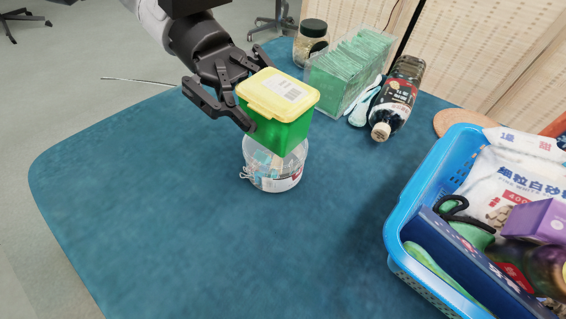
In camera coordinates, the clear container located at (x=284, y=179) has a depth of 0.36 meters.
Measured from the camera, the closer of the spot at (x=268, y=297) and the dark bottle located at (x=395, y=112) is the spot at (x=268, y=297).
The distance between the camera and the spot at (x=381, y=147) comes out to 0.46 meters.
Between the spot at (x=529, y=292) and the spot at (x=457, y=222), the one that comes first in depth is the spot at (x=529, y=292).
